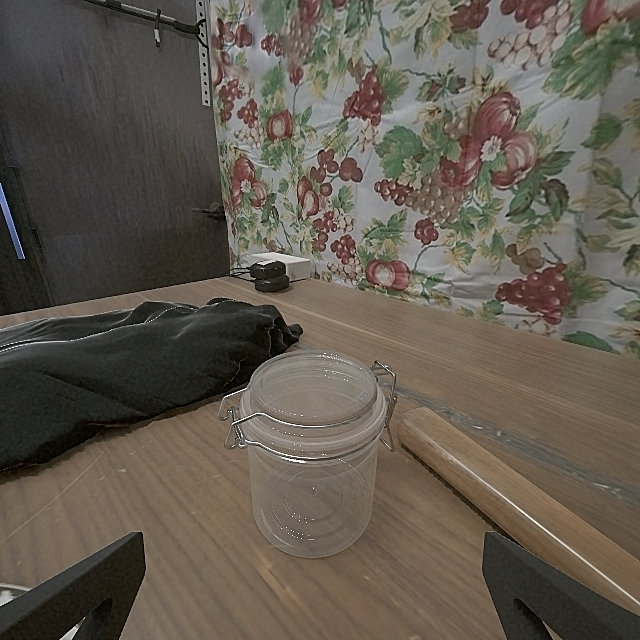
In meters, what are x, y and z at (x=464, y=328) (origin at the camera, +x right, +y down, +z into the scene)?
(0.216, 0.013, 0.476)

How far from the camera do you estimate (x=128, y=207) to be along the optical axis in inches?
62.77

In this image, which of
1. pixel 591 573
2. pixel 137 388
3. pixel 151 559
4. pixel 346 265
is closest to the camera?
pixel 591 573

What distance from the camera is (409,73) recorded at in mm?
491

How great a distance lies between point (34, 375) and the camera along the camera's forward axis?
23.8cm

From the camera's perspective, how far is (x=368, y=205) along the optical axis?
60.9cm

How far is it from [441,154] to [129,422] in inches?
21.45

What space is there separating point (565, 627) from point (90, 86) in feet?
6.528

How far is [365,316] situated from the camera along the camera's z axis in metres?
0.518

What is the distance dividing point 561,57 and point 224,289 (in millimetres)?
607

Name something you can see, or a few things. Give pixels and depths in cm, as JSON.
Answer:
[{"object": "clear container", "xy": [313, 446], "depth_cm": 14.1}, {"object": "black adapter", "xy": [273, 267], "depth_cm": 62.3}]

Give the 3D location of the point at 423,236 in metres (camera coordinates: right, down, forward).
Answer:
(0.181, -0.146, 0.557)

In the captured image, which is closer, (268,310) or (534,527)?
(534,527)

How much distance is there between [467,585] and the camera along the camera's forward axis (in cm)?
16.0

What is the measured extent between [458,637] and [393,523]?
0.055 m

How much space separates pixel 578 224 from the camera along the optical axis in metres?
0.395

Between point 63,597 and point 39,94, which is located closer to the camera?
point 63,597

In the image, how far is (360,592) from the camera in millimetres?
157
